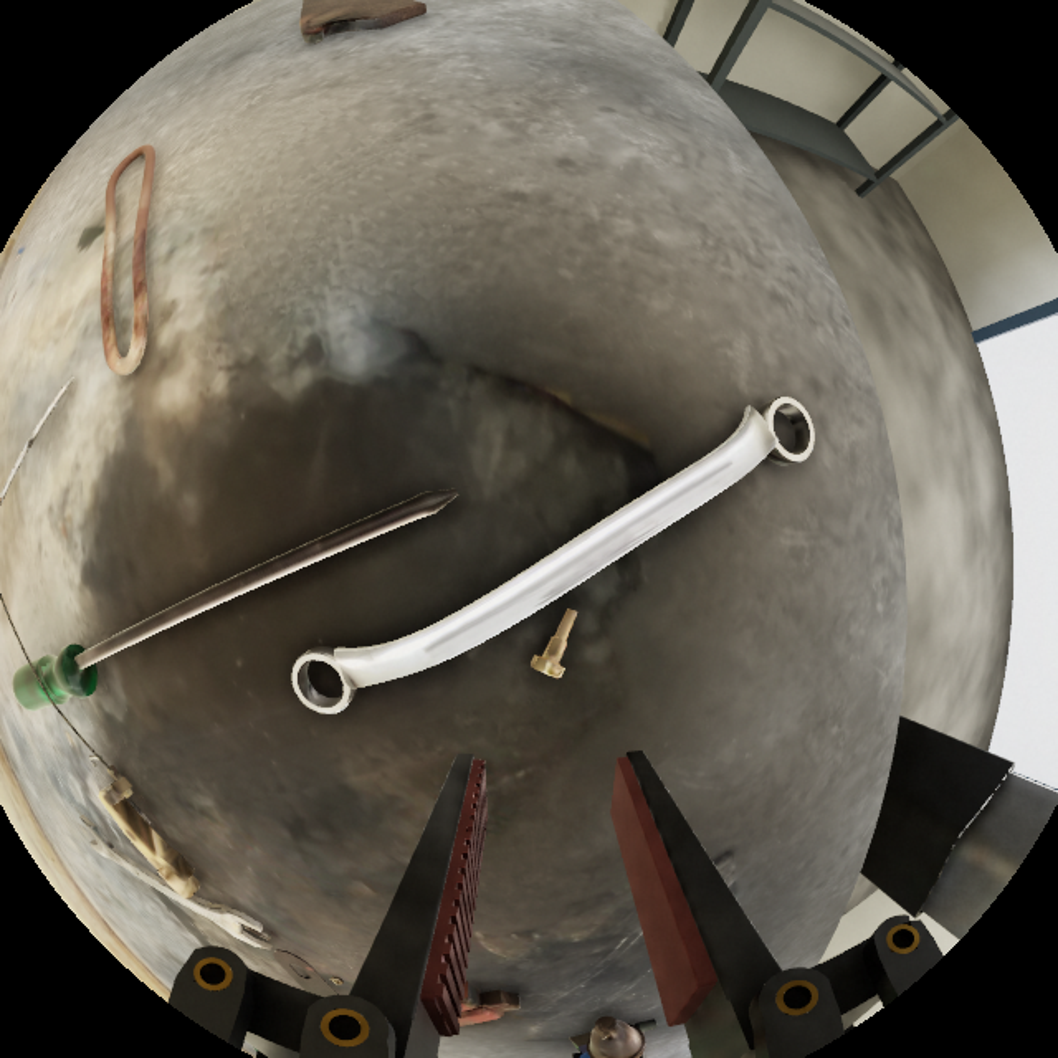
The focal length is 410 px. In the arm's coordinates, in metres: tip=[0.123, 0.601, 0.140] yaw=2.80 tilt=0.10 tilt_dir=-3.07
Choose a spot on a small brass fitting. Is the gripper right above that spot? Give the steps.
Small brass fitting: pixel (549, 667)
Spot straight below the gripper: (530, 713)
Offset right in the picture ≈ 0.006 m
Offset up in the picture ≈ 0.023 m
Picture right, in the arm's axes = (cos(yaw), sin(yaw)) = (cos(2.80), sin(2.80)) = (-0.942, 0.335)
Picture up, in the arm's axes = (-sin(yaw), cos(yaw)) = (-0.335, -0.942)
Move = offset right × picture right + offset up × picture up = 0.006 × (-0.942, 0.335) + 0.023 × (-0.335, -0.942) = (-0.013, -0.020) m
New position = tip + move = (0.123, 0.601) + (-0.013, -0.020) = (0.110, 0.581) m
Length of the move = √((-0.013)² + (-0.020)²) = 0.024 m
Lined up (within 0.02 m)? 0.024 ≥ 0.02, so no
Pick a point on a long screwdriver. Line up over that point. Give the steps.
Long screwdriver: pixel (177, 612)
Spot straight below the gripper: (530, 713)
Offset right in the picture ≈ -0.146 m
Offset up in the picture ≈ 0.037 m
Picture right, in the arm's axes = (cos(yaw), sin(yaw)) = (cos(2.80), sin(2.80)) = (-0.942, 0.335)
Picture up, in the arm's axes = (-sin(yaw), cos(yaw)) = (-0.335, -0.942)
Move = offset right × picture right + offset up × picture up = -0.146 × (-0.942, 0.335) + 0.037 × (-0.335, -0.942) = (0.125, -0.084) m
New position = tip + move = (0.123, 0.601) + (0.125, -0.084) = (0.248, 0.517) m
Length of the move = √(0.125² + (-0.084)²) = 0.151 m
Lined up before moving (within 0.02 m)? 0.151 ≥ 0.02, so no
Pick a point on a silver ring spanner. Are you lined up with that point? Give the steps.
Silver ring spanner: pixel (419, 655)
Spot straight below the gripper: (530, 713)
Offset right in the picture ≈ -0.039 m
Offset up in the picture ≈ 0.029 m
Picture right, in the arm's axes = (cos(yaw), sin(yaw)) = (cos(2.80), sin(2.80)) = (-0.942, 0.335)
Picture up, in the arm's axes = (-sin(yaw), cos(yaw)) = (-0.335, -0.942)
Move = offset right × picture right + offset up × picture up = -0.039 × (-0.942, 0.335) + 0.029 × (-0.335, -0.942) = (0.027, -0.040) m
New position = tip + move = (0.123, 0.601) + (0.027, -0.040) = (0.150, 0.561) m
Length of the move = √(0.027² + (-0.040)²) = 0.048 m
Lined up (within 0.02 m)? 0.048 ≥ 0.02, so no
